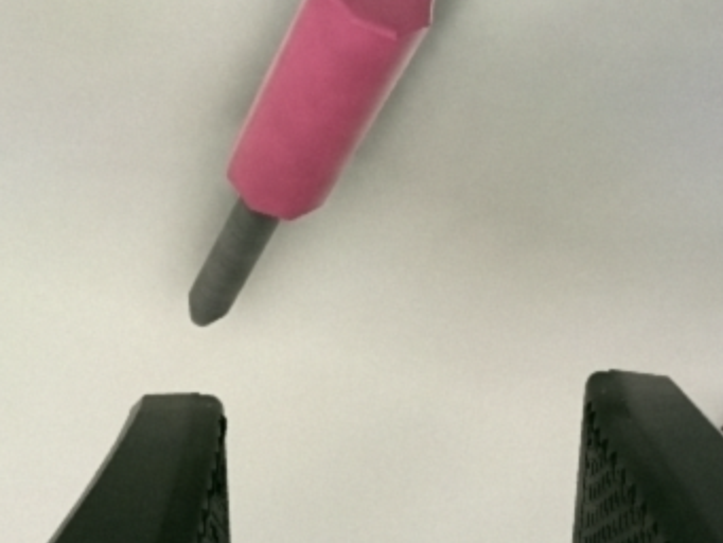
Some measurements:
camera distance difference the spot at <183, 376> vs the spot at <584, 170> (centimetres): 4
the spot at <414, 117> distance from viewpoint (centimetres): 19
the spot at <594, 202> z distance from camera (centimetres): 20
